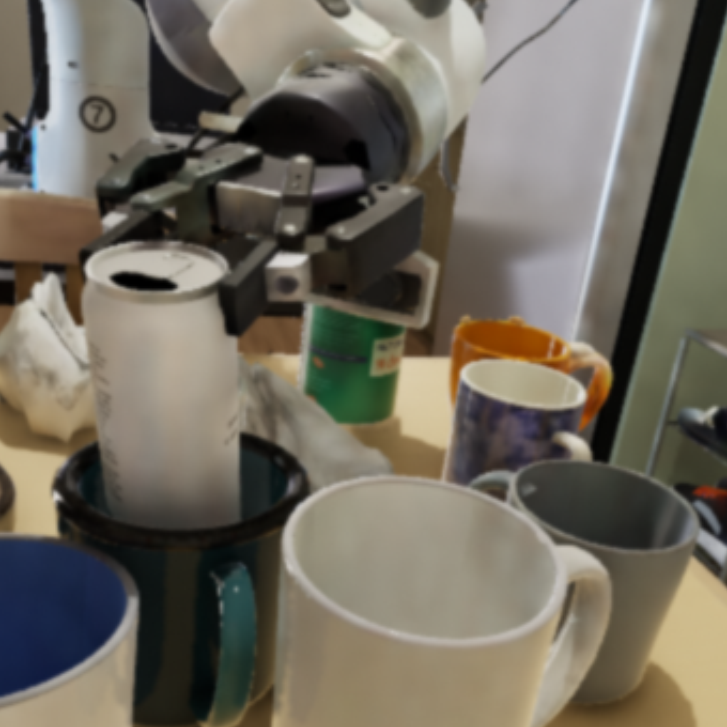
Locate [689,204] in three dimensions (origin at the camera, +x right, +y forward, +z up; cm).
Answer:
(64.1, 153.9, 31.3)

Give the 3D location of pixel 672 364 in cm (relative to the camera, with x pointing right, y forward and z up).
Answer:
(66.4, 167.6, -0.2)

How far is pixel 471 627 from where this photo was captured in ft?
0.972

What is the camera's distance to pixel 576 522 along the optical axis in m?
0.413

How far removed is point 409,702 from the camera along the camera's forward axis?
0.709ft

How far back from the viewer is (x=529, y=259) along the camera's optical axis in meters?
1.790

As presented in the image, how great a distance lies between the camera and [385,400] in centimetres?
61.9

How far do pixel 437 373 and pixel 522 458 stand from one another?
0.293m

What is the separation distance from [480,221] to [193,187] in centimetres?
176.6

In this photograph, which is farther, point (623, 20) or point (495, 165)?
point (495, 165)

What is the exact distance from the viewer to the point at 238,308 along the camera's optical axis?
0.938ft

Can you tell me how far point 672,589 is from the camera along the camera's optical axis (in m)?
0.344

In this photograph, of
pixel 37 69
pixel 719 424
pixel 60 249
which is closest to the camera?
pixel 60 249

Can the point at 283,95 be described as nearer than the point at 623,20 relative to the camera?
Yes

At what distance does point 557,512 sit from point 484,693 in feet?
0.671

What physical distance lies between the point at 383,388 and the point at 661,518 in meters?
0.268

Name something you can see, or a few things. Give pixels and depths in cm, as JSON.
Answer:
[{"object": "white drink can", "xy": [161, 347], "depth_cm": 27.7}]

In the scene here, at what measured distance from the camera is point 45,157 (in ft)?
3.149
